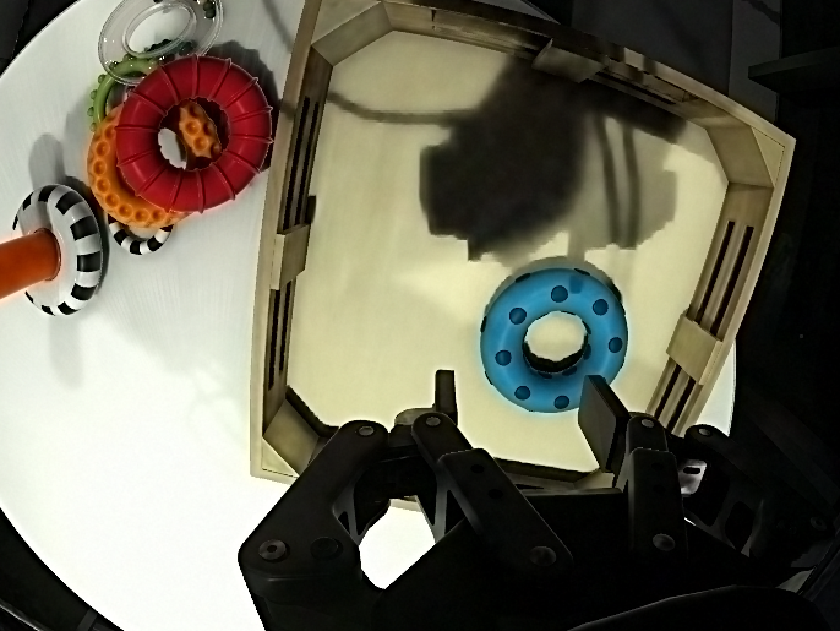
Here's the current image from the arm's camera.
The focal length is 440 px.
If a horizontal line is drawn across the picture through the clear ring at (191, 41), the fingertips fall below it.
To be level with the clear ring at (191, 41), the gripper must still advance 3.1 inches.
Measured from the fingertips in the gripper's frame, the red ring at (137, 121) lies 7.4 inches to the left, 5.0 inches up and 1.9 inches forward.
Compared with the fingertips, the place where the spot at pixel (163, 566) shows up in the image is lower.
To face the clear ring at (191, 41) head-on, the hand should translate 6.9 inches to the left and 7.0 inches up.
